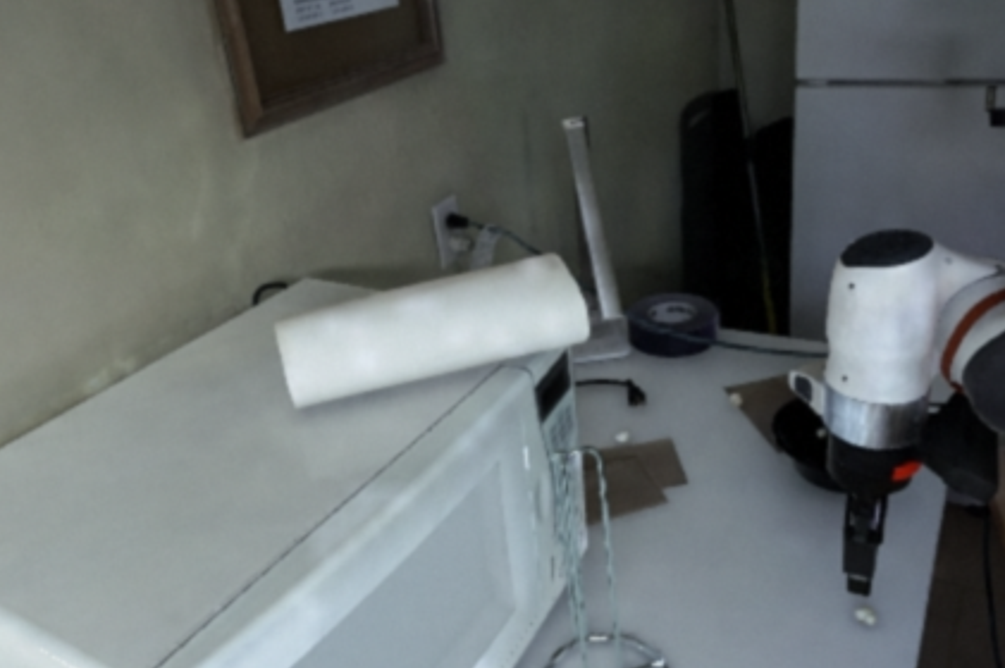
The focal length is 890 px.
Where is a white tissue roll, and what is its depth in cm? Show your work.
Pixel: (495, 299)
Edges: (284, 362), (582, 293)
Apparent size = sqrt((582 - 284)^2 + (362 - 293)^2) = 306 px
True size ≈ 28.1 cm
Distance from the camera = focal length * true size / apparent size = 890 * 28.1 / 306 = 81.7 cm
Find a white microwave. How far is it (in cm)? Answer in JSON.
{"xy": [189, 552], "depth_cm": 65.4}
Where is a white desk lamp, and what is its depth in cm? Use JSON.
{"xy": [609, 339], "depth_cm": 152.2}
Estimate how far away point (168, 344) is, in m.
1.036
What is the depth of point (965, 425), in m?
0.786
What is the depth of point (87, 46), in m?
0.905
